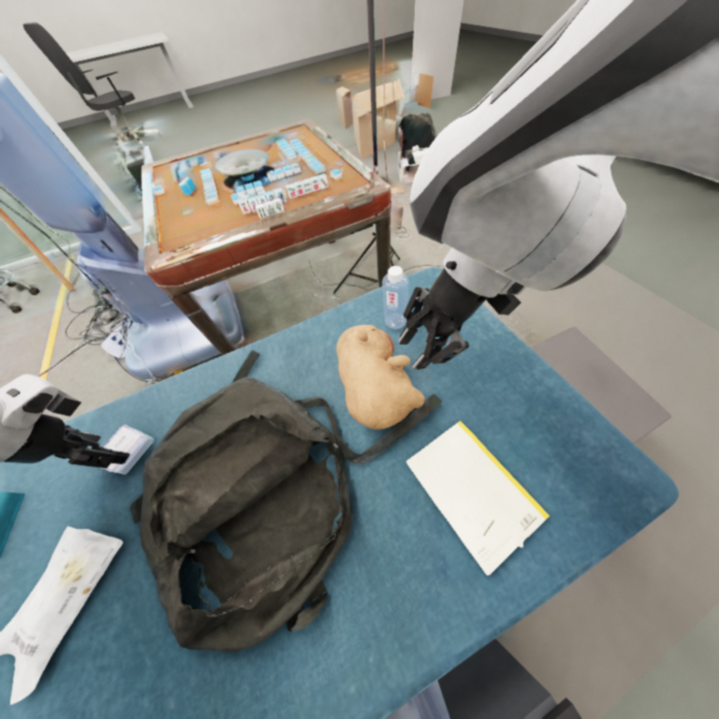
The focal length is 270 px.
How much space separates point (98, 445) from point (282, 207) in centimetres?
94.5

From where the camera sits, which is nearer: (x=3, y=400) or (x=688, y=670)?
(x=3, y=400)

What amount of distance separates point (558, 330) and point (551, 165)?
1708 millimetres

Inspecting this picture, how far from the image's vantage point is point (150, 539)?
1.582 feet

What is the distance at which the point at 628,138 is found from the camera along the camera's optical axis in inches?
3.84

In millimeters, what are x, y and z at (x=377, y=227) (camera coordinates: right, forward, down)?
(83, 1236, -599)

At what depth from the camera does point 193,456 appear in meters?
0.45

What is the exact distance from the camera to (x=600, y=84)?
9.1cm

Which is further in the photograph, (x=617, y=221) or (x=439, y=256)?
(x=439, y=256)

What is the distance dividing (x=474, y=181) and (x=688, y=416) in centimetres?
186.5

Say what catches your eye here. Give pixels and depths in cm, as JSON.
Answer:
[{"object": "dark backpack", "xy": [197, 483], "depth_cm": 43.7}, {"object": "clear water bottle", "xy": [390, 298], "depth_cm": 60.3}, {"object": "white book", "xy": [489, 526], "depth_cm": 46.2}, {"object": "plush animal toy", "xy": [381, 394], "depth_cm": 48.0}]

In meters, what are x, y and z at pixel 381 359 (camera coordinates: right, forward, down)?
(0.043, 0.529, 0.001)

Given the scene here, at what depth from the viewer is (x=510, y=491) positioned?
19.23 inches

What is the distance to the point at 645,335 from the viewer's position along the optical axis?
1.52m

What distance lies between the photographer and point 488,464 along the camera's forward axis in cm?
51.5

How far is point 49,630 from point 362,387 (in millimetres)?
613

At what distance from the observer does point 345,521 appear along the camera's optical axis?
1.502 feet

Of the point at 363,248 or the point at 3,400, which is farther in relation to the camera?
the point at 363,248
